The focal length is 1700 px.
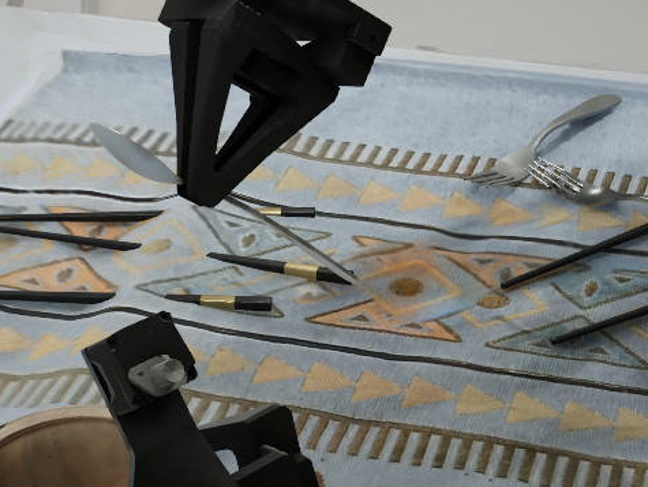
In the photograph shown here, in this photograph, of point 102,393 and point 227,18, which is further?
point 227,18

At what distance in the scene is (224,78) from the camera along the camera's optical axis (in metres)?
0.742

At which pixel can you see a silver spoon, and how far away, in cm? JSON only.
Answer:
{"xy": [134, 161], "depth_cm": 73.5}

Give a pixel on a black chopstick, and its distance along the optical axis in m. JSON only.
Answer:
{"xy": [585, 253], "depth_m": 0.989}

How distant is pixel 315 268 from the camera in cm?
98.0

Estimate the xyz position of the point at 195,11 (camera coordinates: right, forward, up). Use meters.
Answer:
(-0.058, 0.763, 0.104)

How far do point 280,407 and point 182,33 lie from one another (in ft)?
0.683

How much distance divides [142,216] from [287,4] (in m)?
0.309

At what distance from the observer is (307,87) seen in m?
0.759

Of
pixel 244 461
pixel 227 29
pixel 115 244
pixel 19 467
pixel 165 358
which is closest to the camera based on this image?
pixel 165 358

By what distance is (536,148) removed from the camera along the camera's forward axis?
1.085 meters

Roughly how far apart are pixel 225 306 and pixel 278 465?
0.360 meters

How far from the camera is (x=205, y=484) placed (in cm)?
57.7

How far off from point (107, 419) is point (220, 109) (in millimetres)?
153

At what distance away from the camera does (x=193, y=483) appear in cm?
57.3

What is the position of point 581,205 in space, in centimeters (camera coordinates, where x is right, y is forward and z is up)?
(15.6, 103.6, 2.3)

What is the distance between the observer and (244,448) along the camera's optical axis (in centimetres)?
63.4

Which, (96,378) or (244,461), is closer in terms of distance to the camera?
(96,378)

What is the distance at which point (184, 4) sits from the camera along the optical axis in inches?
30.55
